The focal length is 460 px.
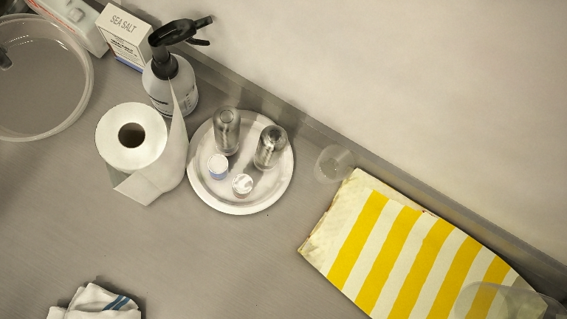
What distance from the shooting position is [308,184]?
101.5 centimetres

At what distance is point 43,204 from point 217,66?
1.490 ft

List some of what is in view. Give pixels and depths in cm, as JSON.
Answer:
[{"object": "small shaker", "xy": [246, 184], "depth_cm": 90.8}, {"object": "metallic grinder", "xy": [229, 117], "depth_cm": 79.6}, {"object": "yellow striped cloth", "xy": [376, 247], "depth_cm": 99.8}, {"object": "spray bottle", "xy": [173, 33], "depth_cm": 72.8}, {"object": "drinking glass", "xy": [343, 163], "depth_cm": 97.4}, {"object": "paper towel roll", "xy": [136, 131], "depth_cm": 76.6}]

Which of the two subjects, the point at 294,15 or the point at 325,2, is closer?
the point at 325,2

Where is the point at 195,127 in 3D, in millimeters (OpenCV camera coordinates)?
(-194, -71, 1011)

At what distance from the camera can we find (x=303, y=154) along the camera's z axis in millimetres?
1027

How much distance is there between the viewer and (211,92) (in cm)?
103.1

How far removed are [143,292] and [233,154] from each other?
337 millimetres

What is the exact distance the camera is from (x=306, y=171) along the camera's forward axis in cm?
102.0

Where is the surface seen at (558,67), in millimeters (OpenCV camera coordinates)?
(275, -92, 460)

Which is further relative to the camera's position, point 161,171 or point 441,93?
point 161,171

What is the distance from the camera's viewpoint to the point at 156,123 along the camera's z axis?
2.356 feet

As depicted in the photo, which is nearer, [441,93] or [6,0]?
[441,93]

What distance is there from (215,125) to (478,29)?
463mm

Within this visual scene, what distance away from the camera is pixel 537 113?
54.4cm

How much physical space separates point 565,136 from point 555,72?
0.125 m

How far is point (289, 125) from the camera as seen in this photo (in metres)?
1.004

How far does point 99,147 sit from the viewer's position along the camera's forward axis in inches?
27.59
